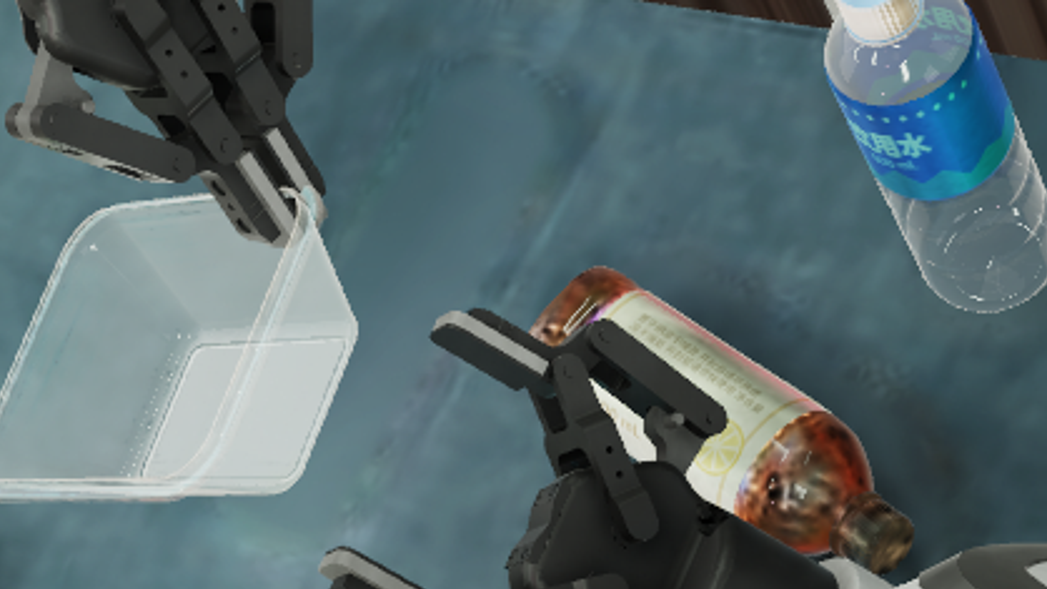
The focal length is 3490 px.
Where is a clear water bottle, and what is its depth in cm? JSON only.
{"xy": [900, 104], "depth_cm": 136.9}
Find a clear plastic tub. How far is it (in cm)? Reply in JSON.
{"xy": [206, 344], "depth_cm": 126.1}
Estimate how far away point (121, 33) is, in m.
1.123
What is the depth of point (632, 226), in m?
1.603
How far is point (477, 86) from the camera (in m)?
1.679
